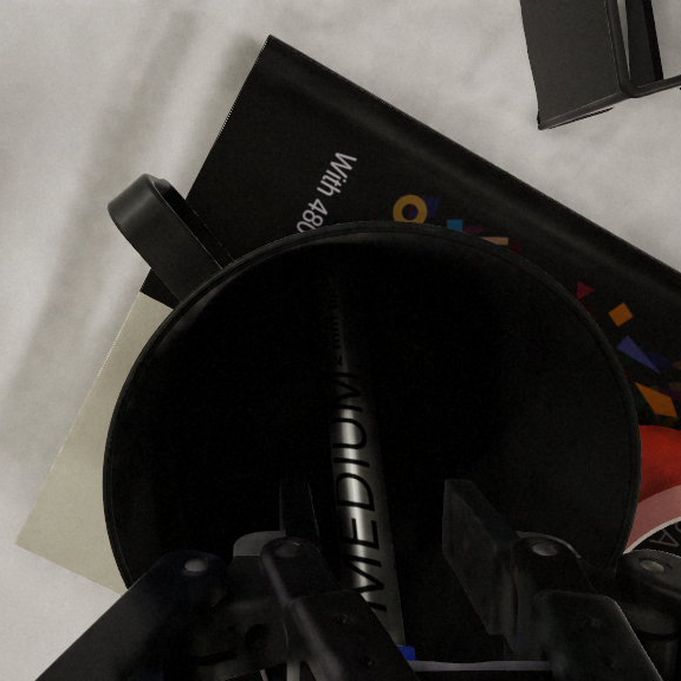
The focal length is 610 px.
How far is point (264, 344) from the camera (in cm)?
22.2
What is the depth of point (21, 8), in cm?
23.1
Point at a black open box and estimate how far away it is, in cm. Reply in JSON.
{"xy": [568, 75], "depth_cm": 20.9}
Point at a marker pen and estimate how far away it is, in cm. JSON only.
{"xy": [376, 582], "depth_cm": 15.3}
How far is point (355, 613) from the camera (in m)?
0.093
